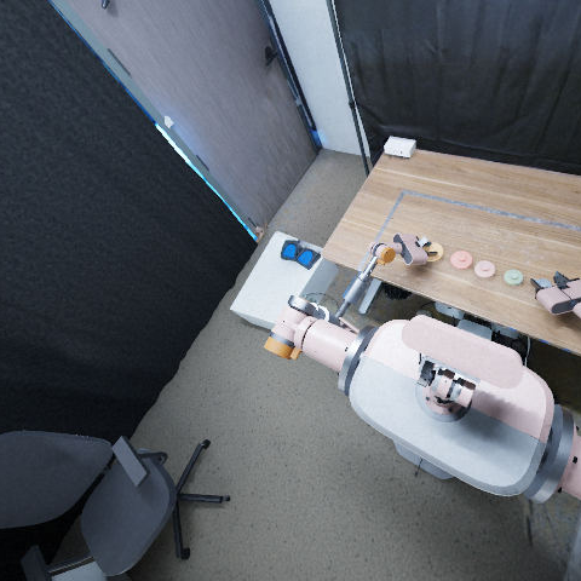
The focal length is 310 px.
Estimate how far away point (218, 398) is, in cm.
226.0
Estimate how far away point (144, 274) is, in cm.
195.5
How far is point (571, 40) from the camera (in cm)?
93.0
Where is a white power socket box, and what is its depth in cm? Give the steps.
Position in the image: (393, 142)
Edge pixels: (385, 144), (415, 149)
Span in pixels = √((415 - 385)² + (149 - 144)²) = 30 px
True span ≈ 15.4 cm
Depth = focal length · true span / span in pixels = 310 · 15.4 / 30 = 159.1 cm
